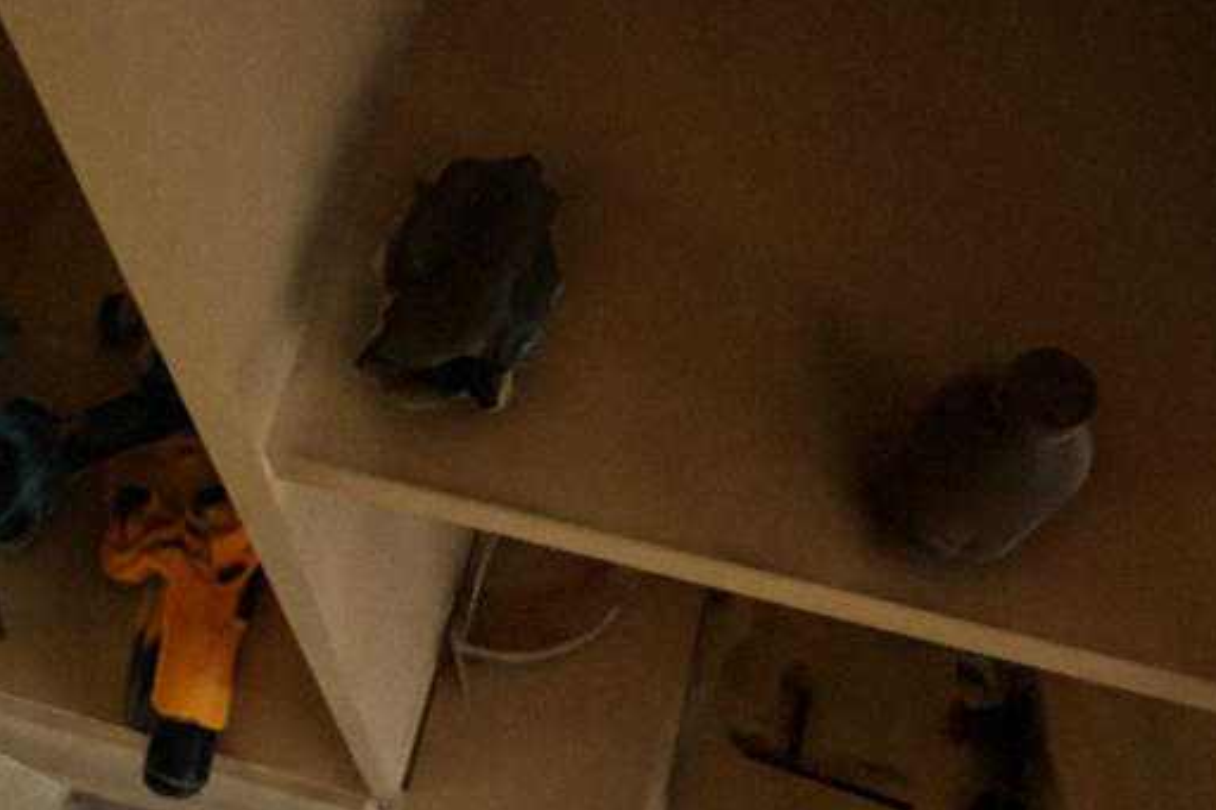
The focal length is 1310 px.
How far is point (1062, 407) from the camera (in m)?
0.244
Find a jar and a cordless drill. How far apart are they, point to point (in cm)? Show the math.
Jar: at (993, 424), depth ~ 25.5 cm
Cordless drill: at (24, 462), depth ~ 83.9 cm
Difference across the image ~ 39.6 cm
Depth difference = 83.9 - 25.5 = 58.4 cm
Total distance = sqrt(difference across the image**2 + depth difference**2) = sqrt(39.6**2 + 58.4**2) = 70.6 cm
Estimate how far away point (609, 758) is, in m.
0.804
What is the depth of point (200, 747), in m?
0.785
